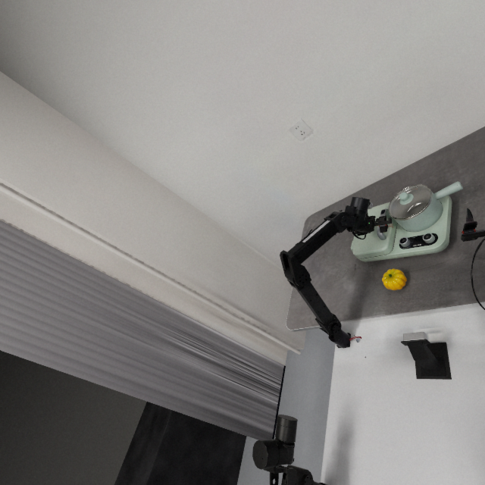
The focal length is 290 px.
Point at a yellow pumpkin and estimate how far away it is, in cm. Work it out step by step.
Pixel: (395, 280)
Opposite edges: (386, 272), (402, 287)
Span in the image = sqrt((402 - 386)^2 + (287 - 272)^2) = 22 px
Physical span: about 7.8 cm
Depth = focal length * physical span / span in the image = 290 * 7.8 / 22 = 102.8 cm
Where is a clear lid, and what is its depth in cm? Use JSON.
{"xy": [420, 194], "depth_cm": 104.5}
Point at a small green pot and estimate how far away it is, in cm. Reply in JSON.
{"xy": [431, 218], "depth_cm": 104.1}
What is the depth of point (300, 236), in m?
2.046
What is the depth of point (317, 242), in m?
0.989
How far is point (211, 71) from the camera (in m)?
1.290
